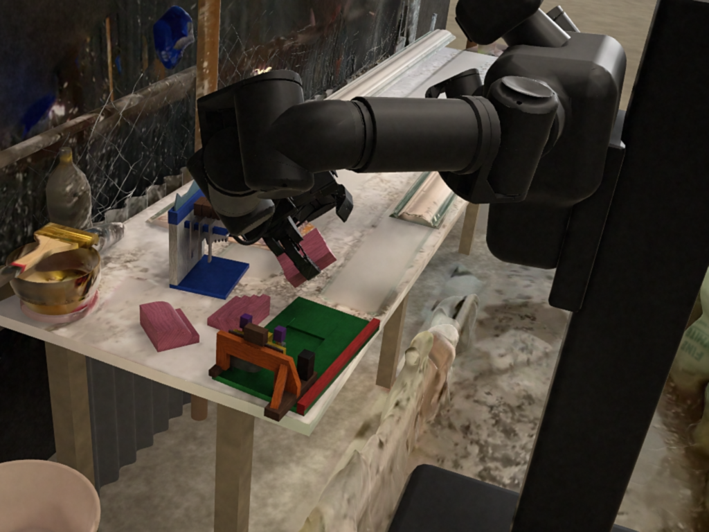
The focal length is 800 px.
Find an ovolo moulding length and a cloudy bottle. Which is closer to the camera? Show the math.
Ovolo moulding length: at (160, 325), depth: about 130.7 cm
Cloudy bottle: at (70, 182), depth: about 150.2 cm
Depths: 130.7 < 150.2
Closer: ovolo moulding length
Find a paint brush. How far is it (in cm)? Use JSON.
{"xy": [58, 233], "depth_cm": 141.1}
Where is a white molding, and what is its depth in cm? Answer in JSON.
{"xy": [383, 71], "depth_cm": 280.3}
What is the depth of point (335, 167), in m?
0.868
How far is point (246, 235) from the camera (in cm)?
126.8
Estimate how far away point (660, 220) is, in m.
1.129
